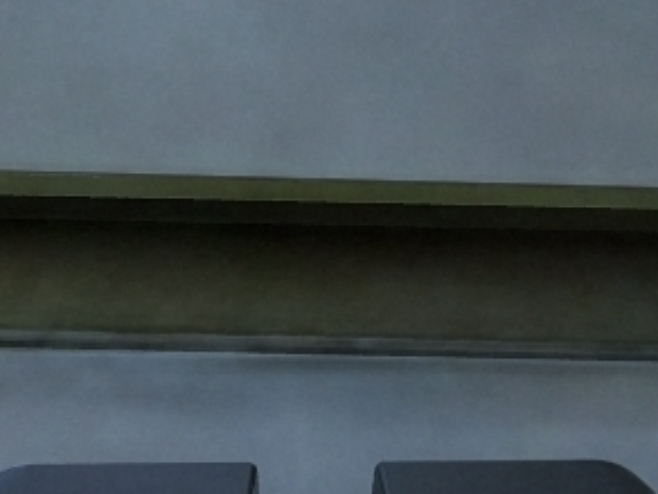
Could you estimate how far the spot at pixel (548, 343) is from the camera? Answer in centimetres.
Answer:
10.5 centimeters
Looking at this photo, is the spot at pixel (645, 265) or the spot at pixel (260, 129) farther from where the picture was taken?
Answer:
The spot at pixel (645, 265)
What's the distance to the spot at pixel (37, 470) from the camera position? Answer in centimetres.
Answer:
4.9 centimeters
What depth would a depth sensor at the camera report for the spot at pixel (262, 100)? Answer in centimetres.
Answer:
6.5 centimeters
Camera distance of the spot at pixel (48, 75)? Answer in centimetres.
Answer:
6.3 centimeters
